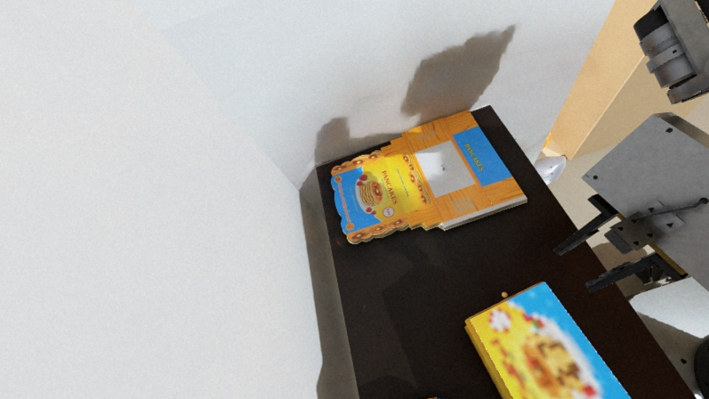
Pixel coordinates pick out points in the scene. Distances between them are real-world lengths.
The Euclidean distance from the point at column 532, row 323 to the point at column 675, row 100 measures 368 millimeters.
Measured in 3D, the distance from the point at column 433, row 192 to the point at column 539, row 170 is 796 millimeters.
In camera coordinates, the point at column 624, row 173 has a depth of 240 millimeters.
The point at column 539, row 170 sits 1097 millimeters from the camera.
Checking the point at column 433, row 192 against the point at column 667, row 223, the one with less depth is the point at column 667, row 223.
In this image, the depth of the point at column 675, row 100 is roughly 332 millimeters.
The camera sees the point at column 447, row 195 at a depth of 602 millimeters.
